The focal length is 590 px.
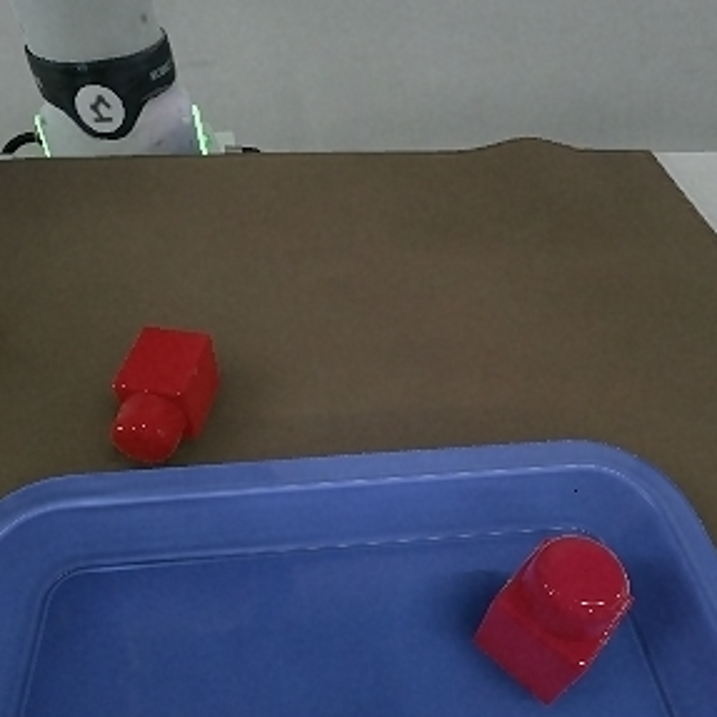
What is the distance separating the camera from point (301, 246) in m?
0.38

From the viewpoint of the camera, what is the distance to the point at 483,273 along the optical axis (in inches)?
14.35

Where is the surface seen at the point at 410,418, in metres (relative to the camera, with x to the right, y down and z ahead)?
(0.025, 0.030, 0.280)

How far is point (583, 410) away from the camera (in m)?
0.29

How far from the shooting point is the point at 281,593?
212 mm

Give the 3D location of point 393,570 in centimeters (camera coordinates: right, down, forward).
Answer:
(1.3, 8.3, 21.9)

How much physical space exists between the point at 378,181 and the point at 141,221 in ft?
0.55

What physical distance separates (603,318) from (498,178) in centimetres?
15.5

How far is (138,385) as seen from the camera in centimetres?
24.6

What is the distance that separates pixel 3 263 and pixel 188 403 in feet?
0.65

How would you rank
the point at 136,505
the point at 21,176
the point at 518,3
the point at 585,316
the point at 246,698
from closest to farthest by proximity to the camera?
the point at 246,698 → the point at 136,505 → the point at 585,316 → the point at 21,176 → the point at 518,3

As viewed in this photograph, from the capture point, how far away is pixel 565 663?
162 mm

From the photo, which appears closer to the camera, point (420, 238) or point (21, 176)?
point (420, 238)

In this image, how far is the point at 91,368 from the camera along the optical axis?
30.0 centimetres

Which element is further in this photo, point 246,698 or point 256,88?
point 256,88

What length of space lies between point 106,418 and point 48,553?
0.259ft

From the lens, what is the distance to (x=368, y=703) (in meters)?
0.18

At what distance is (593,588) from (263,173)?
1.223 feet

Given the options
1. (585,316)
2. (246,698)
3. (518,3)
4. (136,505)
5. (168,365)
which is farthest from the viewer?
(518,3)

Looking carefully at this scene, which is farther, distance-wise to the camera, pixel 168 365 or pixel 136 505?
pixel 168 365

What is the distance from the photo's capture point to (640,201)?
0.43m

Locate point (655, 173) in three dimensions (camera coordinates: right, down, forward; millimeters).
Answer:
(220, -133, 458)

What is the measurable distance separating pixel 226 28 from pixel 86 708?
3.283 feet
